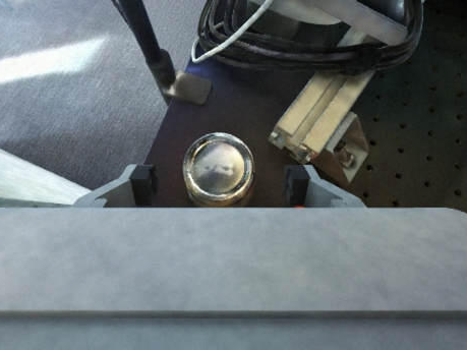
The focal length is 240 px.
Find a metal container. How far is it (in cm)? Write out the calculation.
Pixel: (210, 164)
Endpoints: (183, 169), (254, 169)
Size in pixels = 254 - 183 = 71 px
Physical size: about 4.7 cm
Distance from the camera = focal length * physical size / size in pixels = 240 * 4.7 / 71 = 15.9 cm
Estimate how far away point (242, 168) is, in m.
0.159
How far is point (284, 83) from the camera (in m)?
0.257
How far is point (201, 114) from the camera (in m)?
0.247
